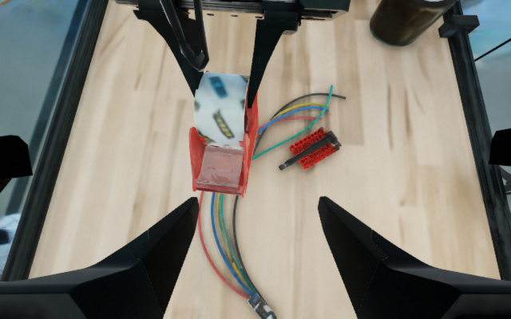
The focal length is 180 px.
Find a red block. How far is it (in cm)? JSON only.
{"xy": [310, 157], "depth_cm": 29.8}
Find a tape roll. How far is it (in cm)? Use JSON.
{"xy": [221, 100], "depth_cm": 17.1}
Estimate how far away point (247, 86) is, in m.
0.174
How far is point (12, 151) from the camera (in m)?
0.011
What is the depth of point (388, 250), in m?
0.071
